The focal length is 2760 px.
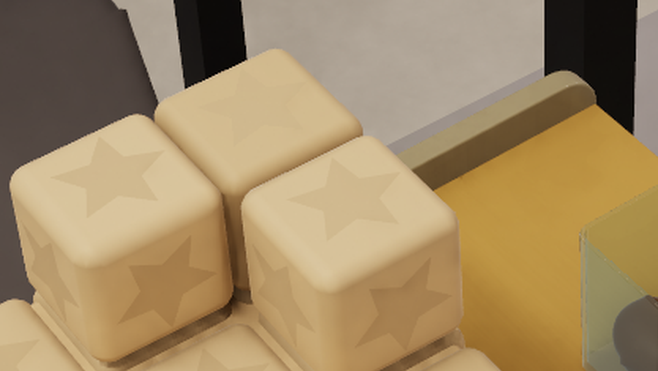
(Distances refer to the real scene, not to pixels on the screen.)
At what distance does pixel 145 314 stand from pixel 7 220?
928 millimetres

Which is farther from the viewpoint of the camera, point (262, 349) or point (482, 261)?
point (482, 261)

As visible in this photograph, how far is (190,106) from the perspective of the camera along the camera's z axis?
998mm

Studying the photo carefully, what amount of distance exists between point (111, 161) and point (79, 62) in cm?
104.0

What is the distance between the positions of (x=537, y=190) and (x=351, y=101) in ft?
5.055

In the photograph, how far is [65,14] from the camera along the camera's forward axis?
6.730ft

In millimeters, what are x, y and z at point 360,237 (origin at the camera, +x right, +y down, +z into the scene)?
(11, 18, 945)

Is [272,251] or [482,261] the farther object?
[482,261]

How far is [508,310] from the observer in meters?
1.162

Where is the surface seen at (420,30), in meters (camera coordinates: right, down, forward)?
(0.093, -0.158, 2.820)

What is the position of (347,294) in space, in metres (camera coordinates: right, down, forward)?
(0.006, 0.037, 0.939)

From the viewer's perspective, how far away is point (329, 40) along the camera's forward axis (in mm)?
2818

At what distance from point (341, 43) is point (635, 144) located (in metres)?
1.593

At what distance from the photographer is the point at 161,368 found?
0.988 meters

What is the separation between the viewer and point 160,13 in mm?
2863

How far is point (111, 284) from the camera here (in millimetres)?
960

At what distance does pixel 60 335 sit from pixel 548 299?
0.247m

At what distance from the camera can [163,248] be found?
37.97 inches

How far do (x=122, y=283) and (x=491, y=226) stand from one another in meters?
0.276

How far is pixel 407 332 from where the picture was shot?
3.181ft

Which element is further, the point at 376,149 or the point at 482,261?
the point at 482,261
